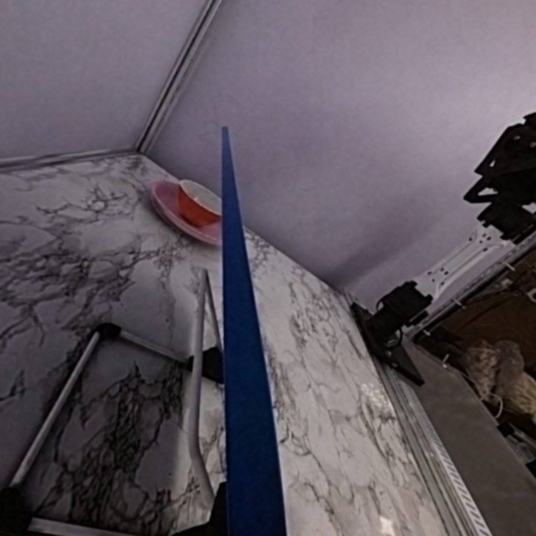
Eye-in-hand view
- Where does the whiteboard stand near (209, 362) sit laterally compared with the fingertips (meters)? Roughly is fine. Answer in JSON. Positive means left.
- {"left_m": 0.02}
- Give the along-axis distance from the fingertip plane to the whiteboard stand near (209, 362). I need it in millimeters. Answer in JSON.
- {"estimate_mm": 205}
